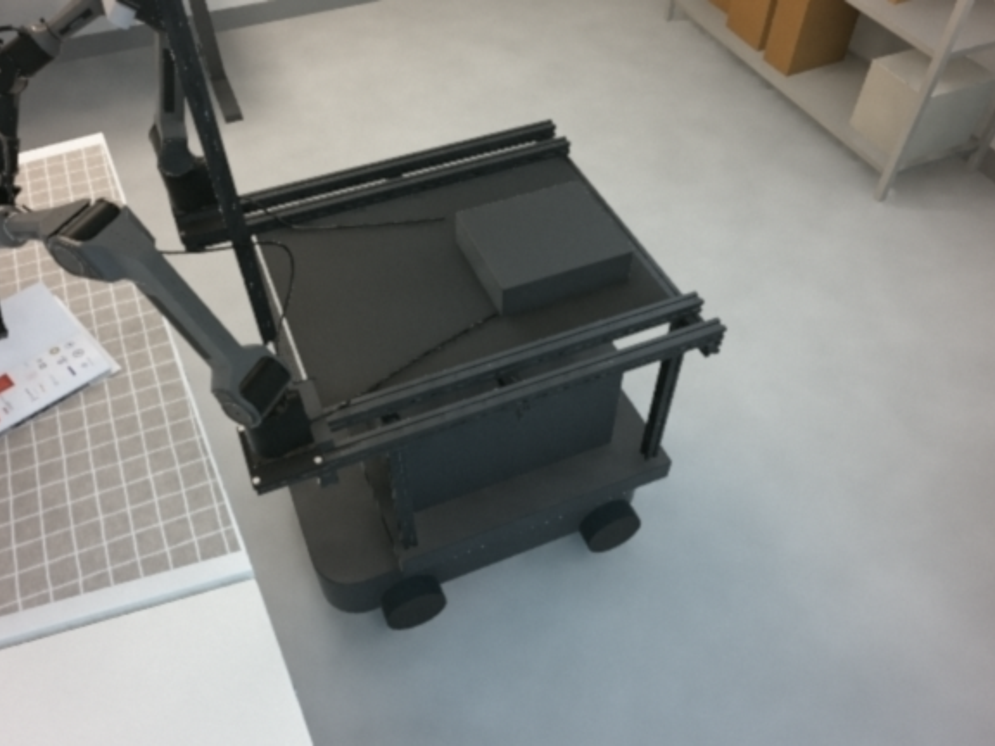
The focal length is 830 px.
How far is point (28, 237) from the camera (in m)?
1.07
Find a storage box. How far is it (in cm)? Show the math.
Position in the image: (532, 263)
Endpoints: (472, 267), (613, 224)
Size in the image = sqrt((613 - 472)**2 + (267 - 224)**2) = 147 px
True size ~ 27.4 cm
Depth = focal length * true size / size in the image = 830 * 27.4 / 147 = 154.7 cm
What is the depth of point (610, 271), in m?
1.51
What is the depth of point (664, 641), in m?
1.84
